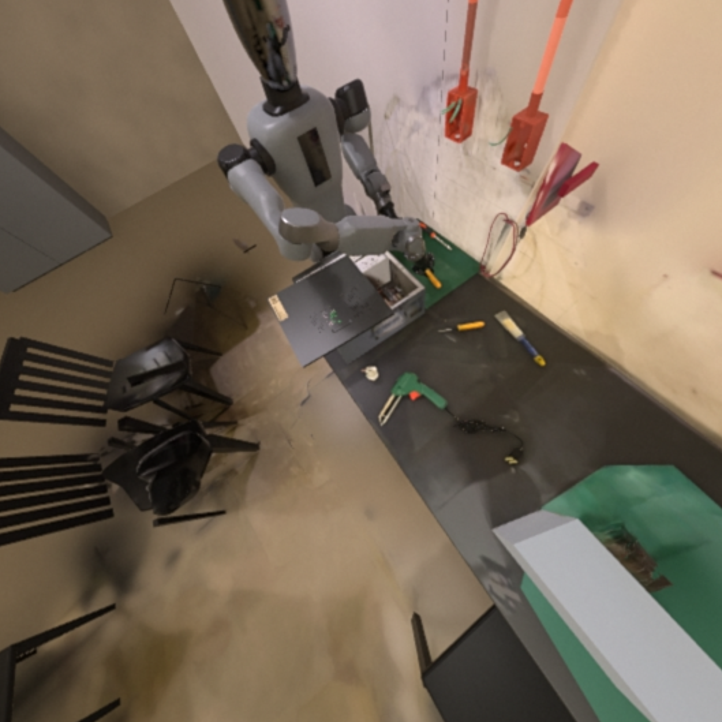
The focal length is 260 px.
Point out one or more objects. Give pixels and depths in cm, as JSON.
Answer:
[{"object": "grey computer case", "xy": [411, 306], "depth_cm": 95.1}, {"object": "dark grey panel", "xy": [291, 315], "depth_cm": 94.7}]

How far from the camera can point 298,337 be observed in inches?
35.69

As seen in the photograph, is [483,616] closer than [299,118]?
No

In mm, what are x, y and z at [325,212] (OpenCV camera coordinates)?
(-134, -577, 988)

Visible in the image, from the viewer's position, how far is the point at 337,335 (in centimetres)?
88.7

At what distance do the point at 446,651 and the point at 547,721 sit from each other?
0.322 meters

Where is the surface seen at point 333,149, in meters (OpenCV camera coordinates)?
(-0.088, -0.700, 0.838)

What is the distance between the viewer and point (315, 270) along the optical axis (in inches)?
40.18

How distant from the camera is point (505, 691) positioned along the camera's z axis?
89.2 cm

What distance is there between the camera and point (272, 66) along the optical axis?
63.2 centimetres

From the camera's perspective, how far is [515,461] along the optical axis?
795 millimetres

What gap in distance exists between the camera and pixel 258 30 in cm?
57.3

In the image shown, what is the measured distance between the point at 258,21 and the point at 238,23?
0.061m

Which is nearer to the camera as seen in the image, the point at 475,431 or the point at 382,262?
the point at 475,431

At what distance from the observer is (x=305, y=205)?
93.5cm

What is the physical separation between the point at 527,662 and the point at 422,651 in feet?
1.214

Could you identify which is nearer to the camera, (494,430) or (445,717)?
(494,430)

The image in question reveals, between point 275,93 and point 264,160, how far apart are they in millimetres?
160
